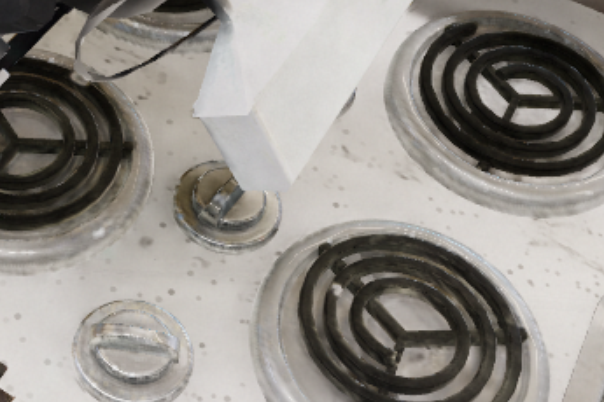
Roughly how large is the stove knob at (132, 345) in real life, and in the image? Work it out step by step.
Real span ≈ 3.6 cm
Edge pixels: (105, 318), (162, 375)
Span in the image = sqrt((162 - 105)^2 + (375 - 318)^2) = 81 px
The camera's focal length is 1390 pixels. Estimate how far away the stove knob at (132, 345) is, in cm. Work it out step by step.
Distance = focal length * real span / span in the image = 1390 * 3.6 / 81 = 61.8 cm
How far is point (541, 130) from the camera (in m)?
0.708
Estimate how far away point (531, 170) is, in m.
0.690
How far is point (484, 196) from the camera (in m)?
0.688
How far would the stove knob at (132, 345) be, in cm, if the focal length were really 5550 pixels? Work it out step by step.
Distance = focal length * real span / span in the image = 5550 * 3.6 / 81 = 246.7 cm
